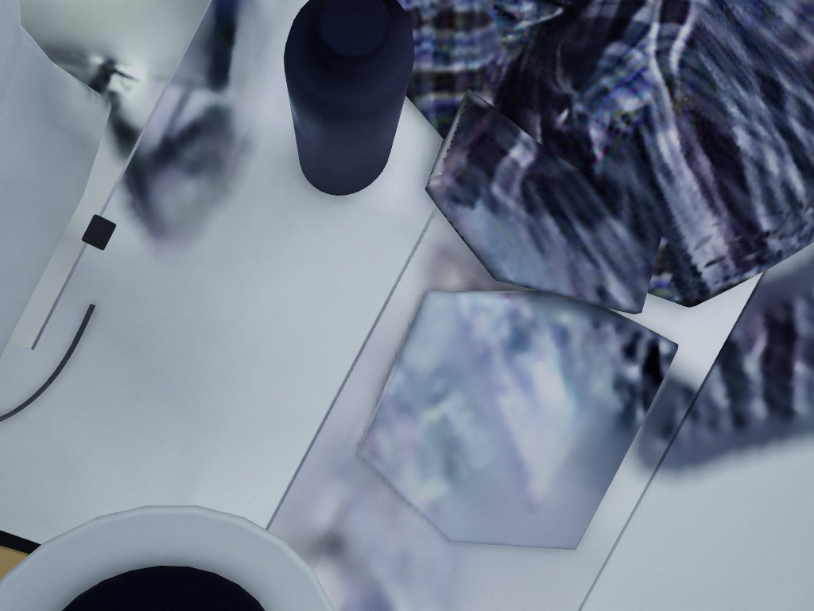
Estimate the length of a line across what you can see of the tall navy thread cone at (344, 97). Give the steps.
Physical size ≈ 6.3 cm
Opposite edges: (288, 97), (405, 97)
Size in pixels = 405 - 288 = 117 px
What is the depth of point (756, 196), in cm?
46.9
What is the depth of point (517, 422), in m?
0.481
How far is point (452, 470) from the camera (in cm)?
48.9
